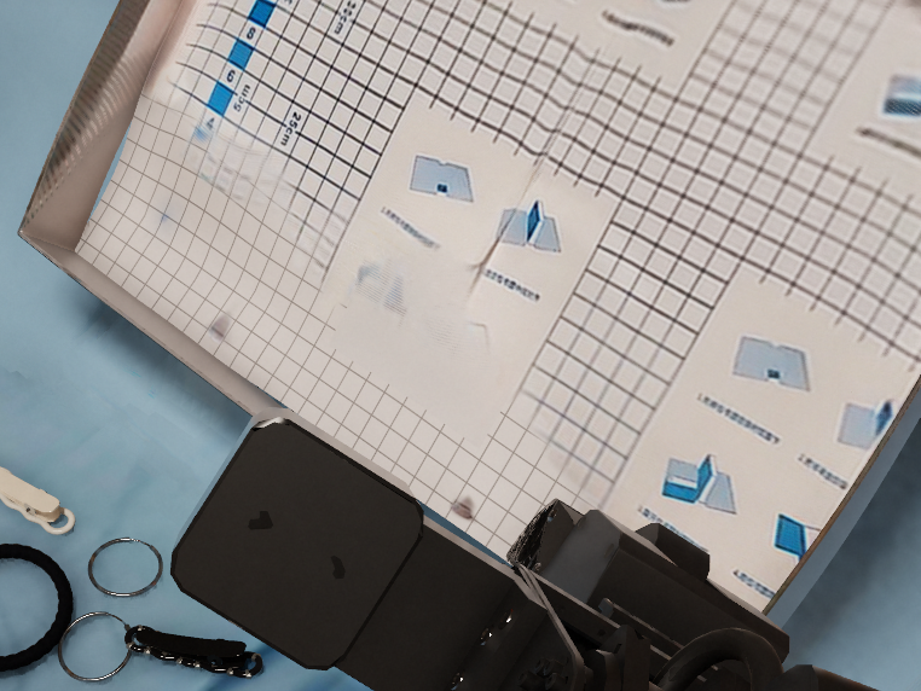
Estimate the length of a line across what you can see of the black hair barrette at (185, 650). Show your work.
True size ≈ 5.6 cm
Edge pixels: (124, 640), (263, 663)
Size in the image = sqrt((263 - 124)^2 + (663 - 640)^2) = 141 px
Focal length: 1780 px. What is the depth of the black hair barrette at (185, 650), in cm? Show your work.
Depth = focal length * true size / size in the image = 1780 * 5.6 / 141 = 70.7 cm
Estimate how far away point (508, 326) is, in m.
0.65
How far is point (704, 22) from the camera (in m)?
0.62
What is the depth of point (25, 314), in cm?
81.6
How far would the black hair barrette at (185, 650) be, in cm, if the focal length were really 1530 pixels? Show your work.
Depth = focal length * true size / size in the image = 1530 * 5.6 / 141 = 60.8 cm
